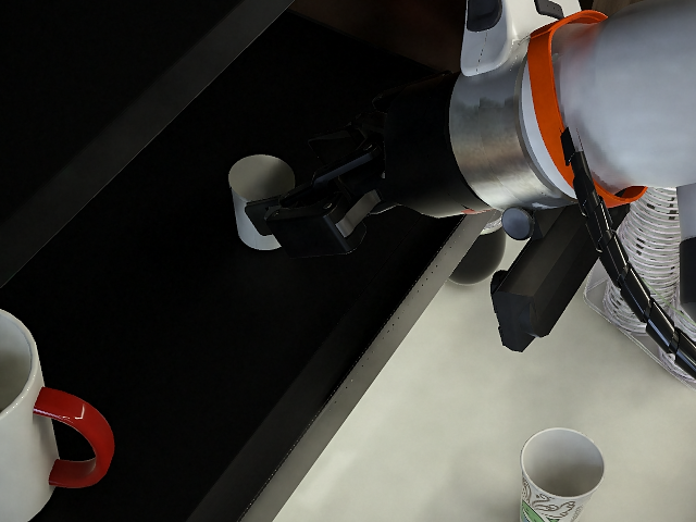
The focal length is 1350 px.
Euclidean distance the surface at column 160, row 59 to the white paper cup located at column 576, row 470 (cm)	104.2
spatial distance the surface at column 618, row 41 to the surface at column 37, row 72 (cm)	25.9
the white paper cup located at column 576, row 470 range from camera (cm)	144.6
d(the surface at column 318, row 393, the surface at column 53, row 278) (cm)	18.0
the surface at column 618, row 41 camera distance (cm)	60.1
the surface at column 53, row 278 depth (cm)	81.8
camera-nearest of the surface at column 160, row 59 and the surface at column 563, row 33	surface at column 160, row 59
the surface at column 37, row 72 camera depth (cm)	48.9
